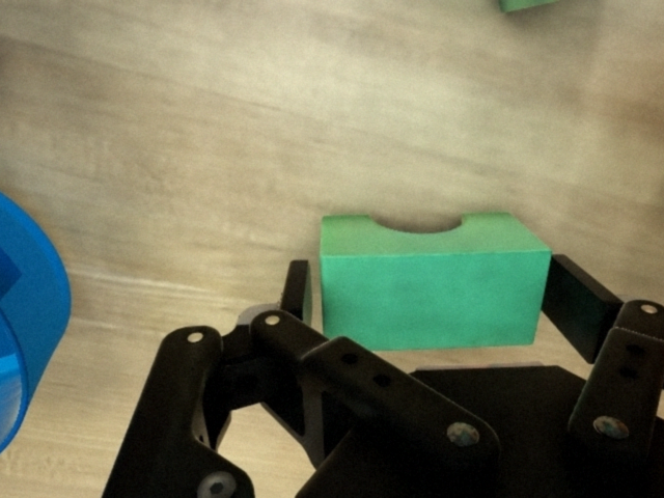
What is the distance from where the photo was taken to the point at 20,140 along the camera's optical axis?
15.9cm

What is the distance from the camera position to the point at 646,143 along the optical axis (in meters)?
0.158

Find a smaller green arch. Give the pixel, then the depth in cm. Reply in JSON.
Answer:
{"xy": [496, 271], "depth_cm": 13.7}

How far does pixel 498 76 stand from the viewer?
5.86 inches

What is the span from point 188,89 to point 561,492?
0.153 meters

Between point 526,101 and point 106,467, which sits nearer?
point 526,101

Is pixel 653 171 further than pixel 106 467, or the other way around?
pixel 106 467

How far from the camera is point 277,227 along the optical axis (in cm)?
17.3

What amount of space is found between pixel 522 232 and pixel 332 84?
0.277ft

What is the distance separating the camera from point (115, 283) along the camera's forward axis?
7.20 inches

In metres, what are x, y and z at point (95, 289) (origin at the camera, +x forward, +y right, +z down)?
(0.184, -0.098, 0.017)

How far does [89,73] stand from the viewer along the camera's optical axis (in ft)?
0.492

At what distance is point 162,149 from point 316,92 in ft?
0.197

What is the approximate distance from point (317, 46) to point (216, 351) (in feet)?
0.342

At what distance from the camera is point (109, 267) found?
7.07 inches

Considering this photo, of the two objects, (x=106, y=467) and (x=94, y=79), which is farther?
(x=106, y=467)

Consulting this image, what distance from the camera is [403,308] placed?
0.142 meters

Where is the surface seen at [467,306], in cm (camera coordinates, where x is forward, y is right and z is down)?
(14.2, 4.6, 1.9)
